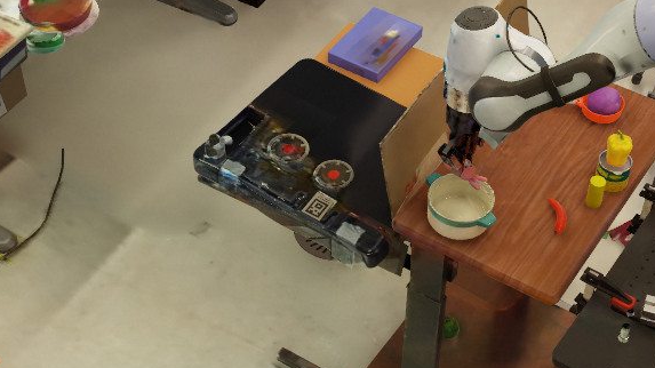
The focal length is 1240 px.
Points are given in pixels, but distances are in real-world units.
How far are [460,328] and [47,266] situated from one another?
108.9cm

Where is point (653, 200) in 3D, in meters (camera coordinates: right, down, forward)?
(0.638, 0.032, 2.403)

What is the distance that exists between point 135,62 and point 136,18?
0.212 metres

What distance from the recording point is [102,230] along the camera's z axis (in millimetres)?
3345

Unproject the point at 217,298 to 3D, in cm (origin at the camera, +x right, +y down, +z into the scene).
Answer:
(-28.0, 29.4, 318.0)

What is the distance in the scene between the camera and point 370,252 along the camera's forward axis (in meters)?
2.423

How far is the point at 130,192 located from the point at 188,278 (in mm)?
356

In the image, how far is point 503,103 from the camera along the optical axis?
75.54 inches

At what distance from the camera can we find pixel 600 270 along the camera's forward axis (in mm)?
3238

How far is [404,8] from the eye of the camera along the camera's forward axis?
400.6cm

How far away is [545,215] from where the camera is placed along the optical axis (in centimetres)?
234.3

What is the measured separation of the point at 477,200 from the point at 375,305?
86.2cm

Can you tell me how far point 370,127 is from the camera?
2.658m

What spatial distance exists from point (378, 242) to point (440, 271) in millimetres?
136

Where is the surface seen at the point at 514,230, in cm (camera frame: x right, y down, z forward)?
(35.3, 8.7, 231.8)

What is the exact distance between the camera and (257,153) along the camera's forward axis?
2606 mm

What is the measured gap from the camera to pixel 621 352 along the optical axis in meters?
2.174

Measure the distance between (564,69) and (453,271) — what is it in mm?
673
